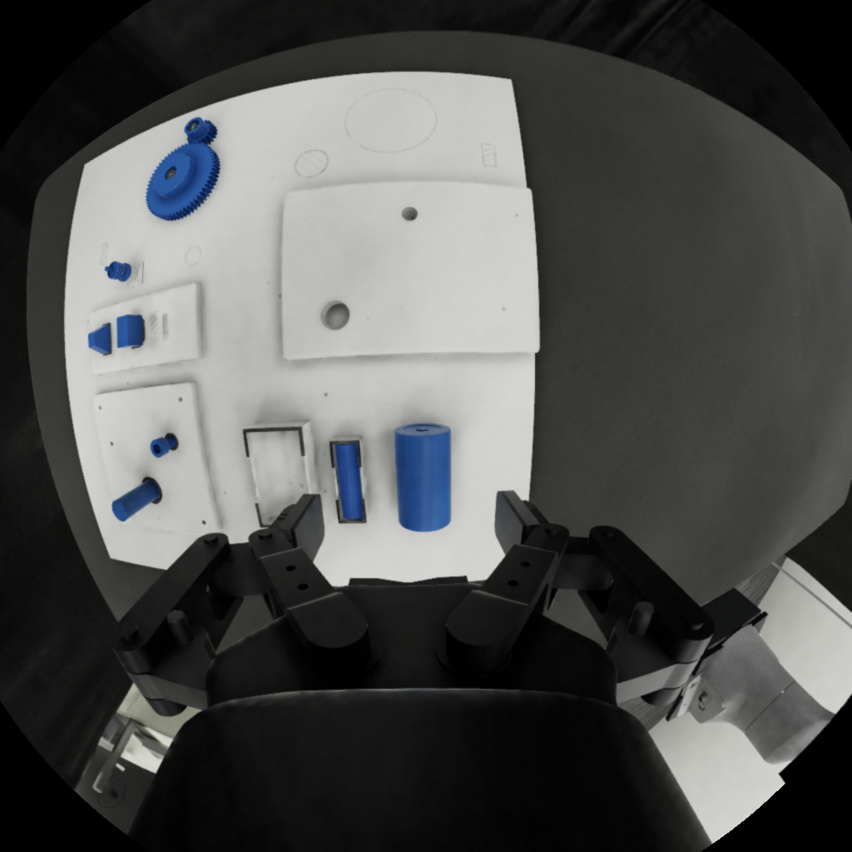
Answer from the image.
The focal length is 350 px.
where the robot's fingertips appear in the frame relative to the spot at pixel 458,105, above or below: Below.
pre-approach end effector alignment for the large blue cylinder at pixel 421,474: Right 0.7 cm, up 0.4 cm.
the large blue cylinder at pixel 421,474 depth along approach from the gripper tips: 3.8 cm.
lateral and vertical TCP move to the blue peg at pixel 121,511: Left 19.5 cm, down 2.1 cm.
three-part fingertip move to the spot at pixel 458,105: Right 3.3 cm, up 25.2 cm, forward 6.3 cm.
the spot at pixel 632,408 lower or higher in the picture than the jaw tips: Higher.
